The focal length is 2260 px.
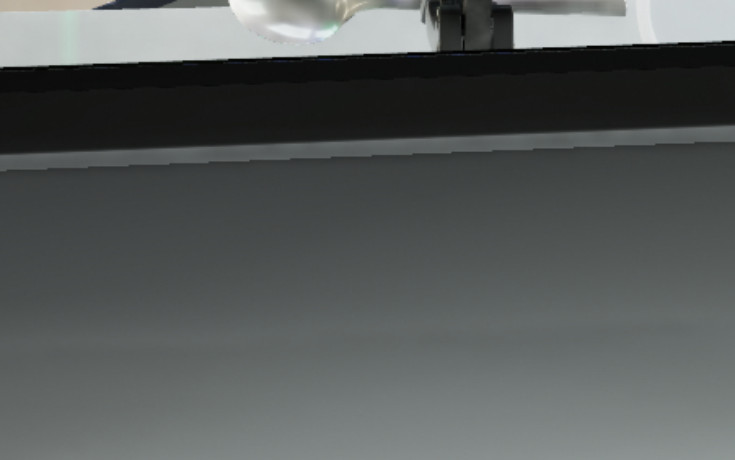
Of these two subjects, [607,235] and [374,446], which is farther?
[374,446]

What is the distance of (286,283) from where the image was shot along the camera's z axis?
42.6 cm

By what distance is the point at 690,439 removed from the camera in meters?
0.524

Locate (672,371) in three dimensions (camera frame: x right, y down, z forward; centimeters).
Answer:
(6.4, 3.0, 47.6)

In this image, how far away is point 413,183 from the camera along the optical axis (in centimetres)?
40.0

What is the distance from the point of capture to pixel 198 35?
1.050 metres

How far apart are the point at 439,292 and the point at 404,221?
0.088 ft

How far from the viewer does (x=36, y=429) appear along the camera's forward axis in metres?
0.487

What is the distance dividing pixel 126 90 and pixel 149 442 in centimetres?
13.7

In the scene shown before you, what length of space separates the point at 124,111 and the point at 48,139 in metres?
0.013

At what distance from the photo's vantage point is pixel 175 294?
0.427 metres

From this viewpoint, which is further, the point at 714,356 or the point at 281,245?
the point at 714,356

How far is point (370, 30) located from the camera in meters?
1.054

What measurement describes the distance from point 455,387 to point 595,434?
52 mm

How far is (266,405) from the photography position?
48.1 cm

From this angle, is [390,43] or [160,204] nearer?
[160,204]

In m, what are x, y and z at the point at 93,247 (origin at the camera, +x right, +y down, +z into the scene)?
(-0.049, 0.003, 0.411)
